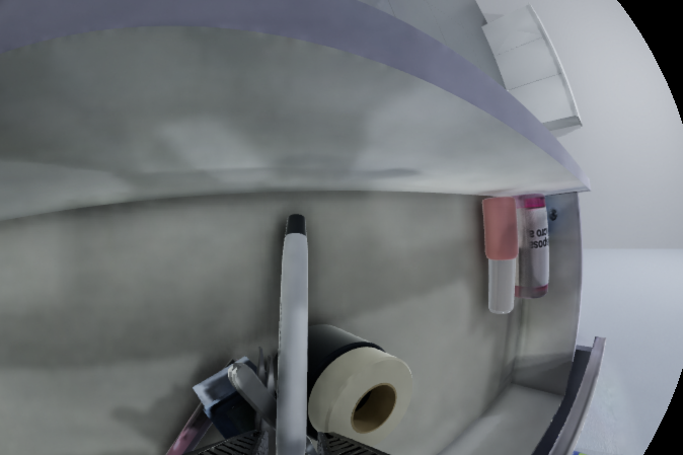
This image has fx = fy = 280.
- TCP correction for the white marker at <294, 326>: 0.0 cm to the right / 4.0 cm up
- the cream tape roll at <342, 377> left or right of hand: right
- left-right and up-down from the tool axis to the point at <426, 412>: 11.2 cm to the right / 6.8 cm down
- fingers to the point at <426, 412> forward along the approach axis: 11.4 cm
